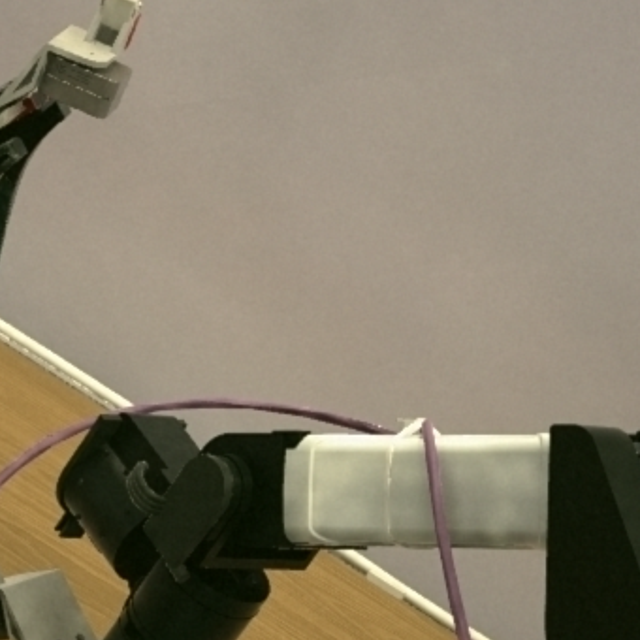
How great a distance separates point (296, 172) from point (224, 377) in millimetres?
159

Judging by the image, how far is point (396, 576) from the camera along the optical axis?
2553mm

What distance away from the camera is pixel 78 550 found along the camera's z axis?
2.362m

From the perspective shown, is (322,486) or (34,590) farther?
(34,590)

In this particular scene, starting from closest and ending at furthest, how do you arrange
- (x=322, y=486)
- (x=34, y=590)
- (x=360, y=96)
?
(x=322, y=486)
(x=34, y=590)
(x=360, y=96)

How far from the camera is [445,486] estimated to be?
175.4 cm

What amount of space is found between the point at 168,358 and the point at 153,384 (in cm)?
2.3

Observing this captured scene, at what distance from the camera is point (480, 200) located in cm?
246.7

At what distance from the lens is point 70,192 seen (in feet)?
8.404

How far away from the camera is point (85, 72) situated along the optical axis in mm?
1986

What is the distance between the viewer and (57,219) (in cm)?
257.0

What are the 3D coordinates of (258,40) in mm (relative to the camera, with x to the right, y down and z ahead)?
(-41, -189, 2490)

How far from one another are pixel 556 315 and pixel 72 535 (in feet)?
1.971

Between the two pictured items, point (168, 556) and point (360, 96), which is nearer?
point (168, 556)

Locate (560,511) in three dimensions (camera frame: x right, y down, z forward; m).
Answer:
(0.109, 0.087, 1.678)

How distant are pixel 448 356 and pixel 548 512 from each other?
2.696 ft

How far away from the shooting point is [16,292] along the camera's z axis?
8.509 ft

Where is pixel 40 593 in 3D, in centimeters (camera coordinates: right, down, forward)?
(-14.9, 14.6, 194.7)

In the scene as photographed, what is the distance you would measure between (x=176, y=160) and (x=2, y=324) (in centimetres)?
17.6

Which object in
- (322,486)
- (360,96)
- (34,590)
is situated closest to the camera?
(322,486)

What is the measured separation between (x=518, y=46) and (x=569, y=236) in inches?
5.17

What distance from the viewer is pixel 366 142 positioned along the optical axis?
8.146 ft
